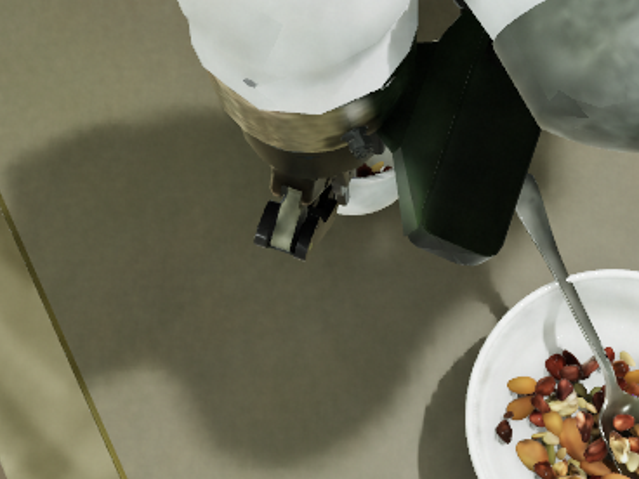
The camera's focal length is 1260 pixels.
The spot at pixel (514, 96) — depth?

20 inches.

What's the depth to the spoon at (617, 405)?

28 inches.

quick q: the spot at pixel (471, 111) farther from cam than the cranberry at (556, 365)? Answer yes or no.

No.

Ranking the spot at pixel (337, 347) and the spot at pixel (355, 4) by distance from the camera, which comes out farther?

The spot at pixel (337, 347).

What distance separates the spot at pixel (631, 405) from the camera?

28 inches.

